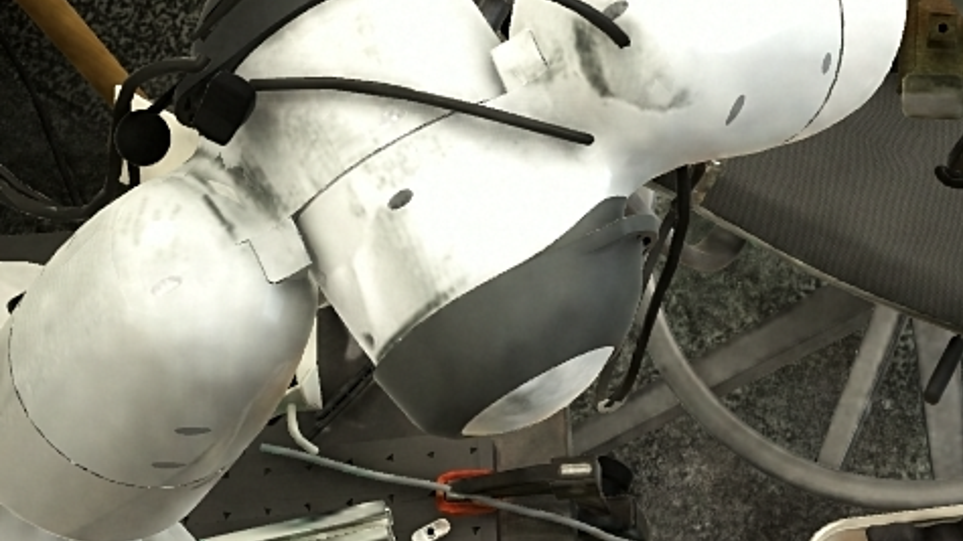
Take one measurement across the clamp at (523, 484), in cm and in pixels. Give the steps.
Physical size ~ 12.4 cm
Endpoints: (448, 472), (638, 504)
Apparent size = sqrt((638 - 448)**2 + (504 - 472)**2) = 193 px
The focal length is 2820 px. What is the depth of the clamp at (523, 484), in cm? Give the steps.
Depth = focal length * physical size / apparent size = 2820 * 12.4 / 193 = 181.2 cm
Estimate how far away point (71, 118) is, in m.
2.80
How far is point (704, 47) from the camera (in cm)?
107.5
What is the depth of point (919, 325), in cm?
243.9
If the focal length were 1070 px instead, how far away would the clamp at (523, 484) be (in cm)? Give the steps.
Depth = focal length * physical size / apparent size = 1070 * 12.4 / 193 = 68.7 cm
